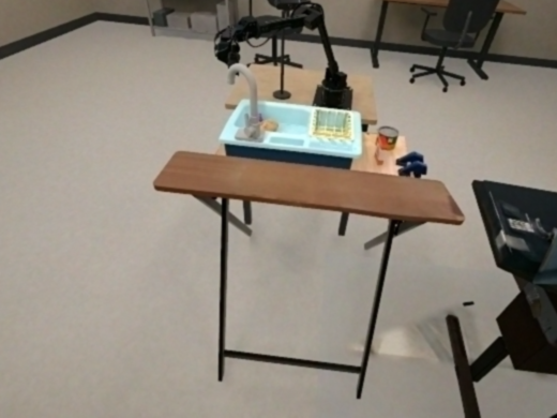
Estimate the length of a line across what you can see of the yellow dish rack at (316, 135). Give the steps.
True size ≈ 12.6 cm
Edge pixels: (310, 122), (353, 126)
Apparent size = √((353 - 310)² + (126 - 122)²) = 43 px
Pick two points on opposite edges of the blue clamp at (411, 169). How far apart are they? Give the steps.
True size ≈ 8.1 cm
Edge pixels: (398, 169), (427, 169)
Apparent size = 427 - 398 = 29 px
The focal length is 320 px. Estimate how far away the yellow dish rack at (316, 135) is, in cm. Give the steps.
Depth = focal length · true size / apparent size = 320 · 12.6 / 43 = 93.8 cm
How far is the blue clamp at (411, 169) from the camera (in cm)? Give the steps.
Depth = focal length · true size / apparent size = 320 · 8.1 / 29 = 89.4 cm
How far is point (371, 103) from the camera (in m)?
1.350
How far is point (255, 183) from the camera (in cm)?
70.4
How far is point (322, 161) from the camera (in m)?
0.876
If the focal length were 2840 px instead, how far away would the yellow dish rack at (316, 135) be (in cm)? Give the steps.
Depth = focal length · true size / apparent size = 2840 · 12.6 / 43 = 832.2 cm
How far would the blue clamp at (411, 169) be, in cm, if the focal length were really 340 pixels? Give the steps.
Depth = focal length · true size / apparent size = 340 · 8.1 / 29 = 95.0 cm
